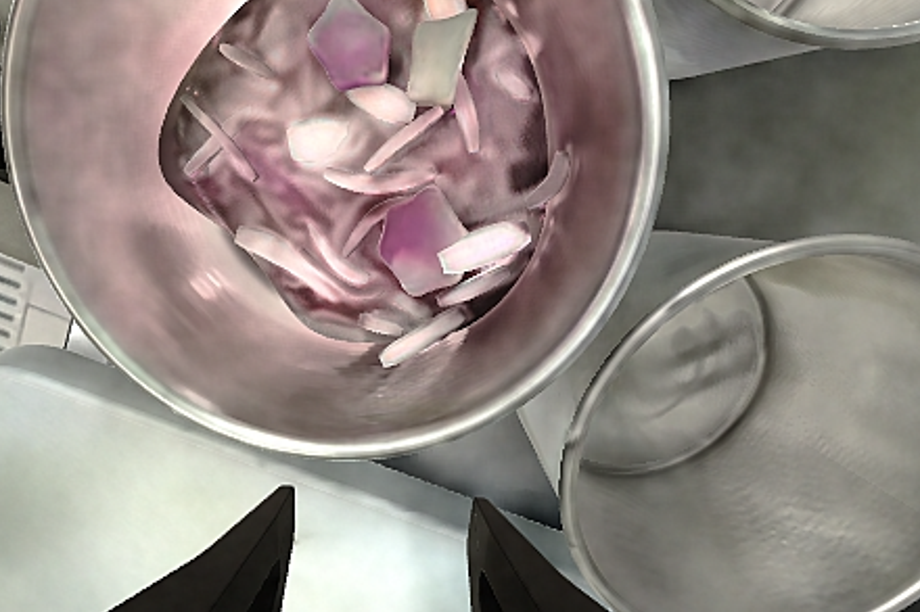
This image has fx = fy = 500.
- camera-to-empty steel pot at 718,481 distance: 21.0 cm
- distance, fingertips to the spot at 235,385: 5.3 cm
- the empty steel pot at 718,481 lateral position vs fingertips: 13.7 cm right
